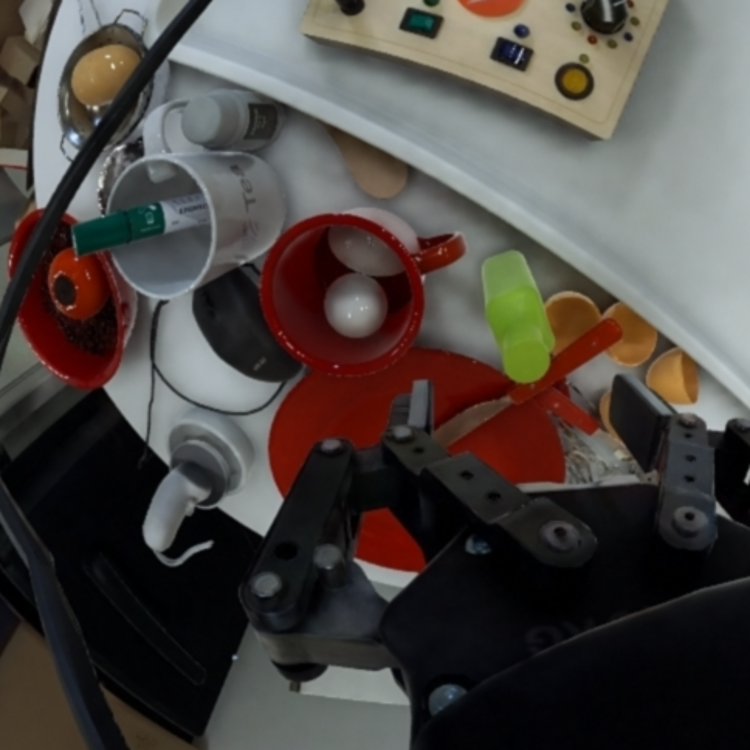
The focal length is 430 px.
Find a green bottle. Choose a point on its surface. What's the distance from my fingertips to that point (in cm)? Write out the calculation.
Where the fingertips would meet: at (521, 391), depth ≈ 16.7 cm
Green bottle: at (535, 337), depth ≈ 19.2 cm
Forward = object depth - fingertip depth = 19.2 - 16.7 = 2.5 cm
Right of the fingertips ≈ 1.2 cm
Down from the fingertips ≈ -2.3 cm
Distance = sqrt(forward^2 + right^2 + down^2) = sqrt(2.5^2 + 1.2^2 + (-2.3)^2) = 3.6 cm
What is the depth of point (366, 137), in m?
0.23
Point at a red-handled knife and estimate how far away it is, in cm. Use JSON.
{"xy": [594, 335], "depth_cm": 26.1}
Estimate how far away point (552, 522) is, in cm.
6.8
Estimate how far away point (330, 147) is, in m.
0.26
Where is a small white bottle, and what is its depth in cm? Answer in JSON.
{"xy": [233, 109], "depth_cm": 19.5}
